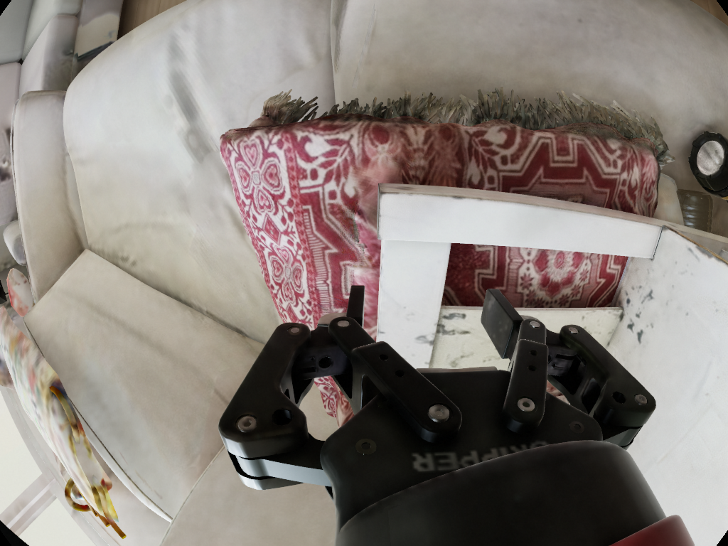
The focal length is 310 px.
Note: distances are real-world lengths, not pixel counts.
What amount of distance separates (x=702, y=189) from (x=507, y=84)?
0.313 m

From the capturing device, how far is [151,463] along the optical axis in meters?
0.355

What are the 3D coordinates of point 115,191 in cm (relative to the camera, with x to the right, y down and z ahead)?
(-62.0, -20.3, 57.2)

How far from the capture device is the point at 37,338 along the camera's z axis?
48.4 cm

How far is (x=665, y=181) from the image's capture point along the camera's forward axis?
21.7 cm

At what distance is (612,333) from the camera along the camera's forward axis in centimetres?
23.3

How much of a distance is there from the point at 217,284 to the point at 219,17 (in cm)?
47.6

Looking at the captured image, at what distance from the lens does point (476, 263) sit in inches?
9.79

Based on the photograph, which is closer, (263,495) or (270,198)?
(270,198)

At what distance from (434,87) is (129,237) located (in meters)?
0.754

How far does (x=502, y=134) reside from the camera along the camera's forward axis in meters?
0.202

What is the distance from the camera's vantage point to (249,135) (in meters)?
0.191

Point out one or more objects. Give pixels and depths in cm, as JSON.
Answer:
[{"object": "colourful floral fabric", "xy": [56, 426], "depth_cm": 25.0}]

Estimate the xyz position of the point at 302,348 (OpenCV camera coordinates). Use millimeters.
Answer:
(-22, 28, 108)

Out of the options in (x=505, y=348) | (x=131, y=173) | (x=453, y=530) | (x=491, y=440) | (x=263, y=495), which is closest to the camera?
(x=453, y=530)

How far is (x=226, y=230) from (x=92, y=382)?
17.09 inches

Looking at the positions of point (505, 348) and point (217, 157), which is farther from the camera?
point (217, 157)

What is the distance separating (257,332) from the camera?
1.882ft
